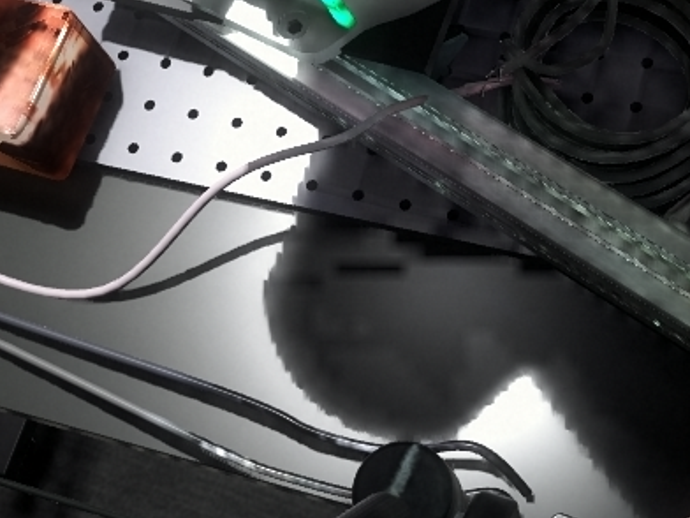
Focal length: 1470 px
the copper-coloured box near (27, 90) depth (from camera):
29.0 inches
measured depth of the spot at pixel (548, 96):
28.6 inches
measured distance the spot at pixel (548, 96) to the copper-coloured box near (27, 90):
10.1 inches
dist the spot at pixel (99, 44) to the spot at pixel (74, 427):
7.8 inches
